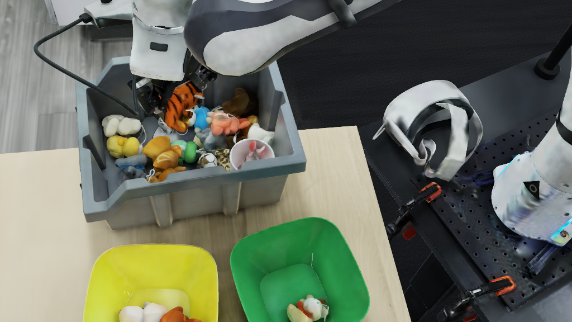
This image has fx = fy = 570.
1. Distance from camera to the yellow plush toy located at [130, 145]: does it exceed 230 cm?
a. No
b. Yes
a
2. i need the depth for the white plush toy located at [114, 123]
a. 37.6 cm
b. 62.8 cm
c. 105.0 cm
c
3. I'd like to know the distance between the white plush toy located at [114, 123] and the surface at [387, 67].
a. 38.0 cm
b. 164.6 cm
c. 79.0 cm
b
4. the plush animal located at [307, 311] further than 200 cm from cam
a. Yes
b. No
b
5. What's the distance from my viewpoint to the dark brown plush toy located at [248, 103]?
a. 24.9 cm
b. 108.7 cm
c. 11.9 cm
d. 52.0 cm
b
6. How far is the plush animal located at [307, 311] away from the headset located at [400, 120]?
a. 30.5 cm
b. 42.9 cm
b
